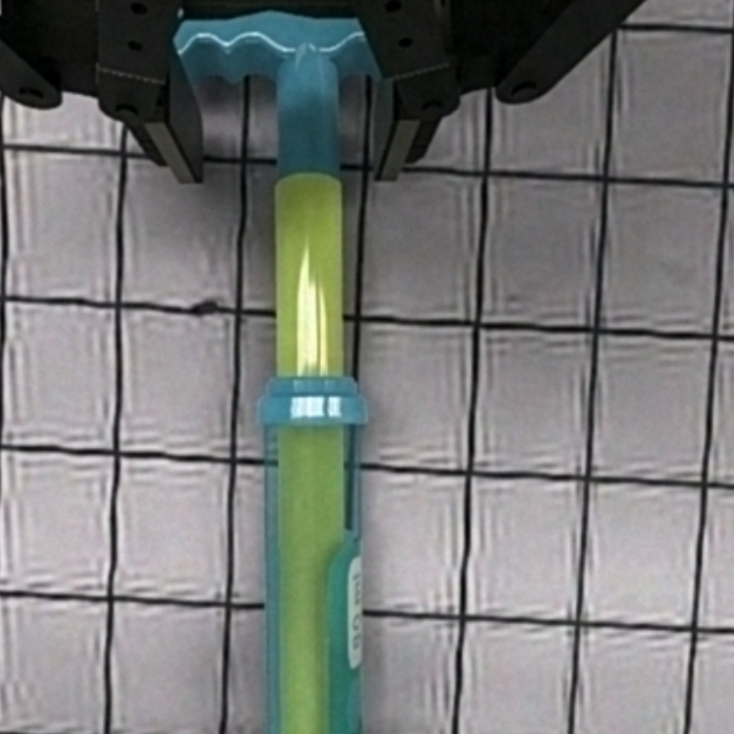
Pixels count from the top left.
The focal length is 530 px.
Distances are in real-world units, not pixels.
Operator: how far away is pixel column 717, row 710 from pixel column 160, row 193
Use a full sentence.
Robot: The estimated distance from pixel column 717, row 710 to pixel column 160, row 193 is 25.0 centimeters.
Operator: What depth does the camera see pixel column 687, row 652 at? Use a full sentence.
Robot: Pixel column 687, row 652 is at a depth of 17.8 centimeters.
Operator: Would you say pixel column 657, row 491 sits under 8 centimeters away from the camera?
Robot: no
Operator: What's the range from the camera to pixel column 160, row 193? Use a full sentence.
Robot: The distance between the camera and pixel column 160, row 193 comes out to 17.3 centimeters.
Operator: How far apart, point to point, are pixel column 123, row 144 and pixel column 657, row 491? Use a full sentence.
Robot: The estimated distance from pixel column 657, row 491 to pixel column 123, row 144 is 20.7 centimeters.
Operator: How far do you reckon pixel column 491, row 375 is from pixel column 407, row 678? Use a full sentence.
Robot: As the crow flies, pixel column 491, row 375 to pixel column 407, row 678 is 10.4 centimeters.
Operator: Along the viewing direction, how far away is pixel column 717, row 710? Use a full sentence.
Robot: Pixel column 717, row 710 has a depth from the camera of 17.7 centimeters.
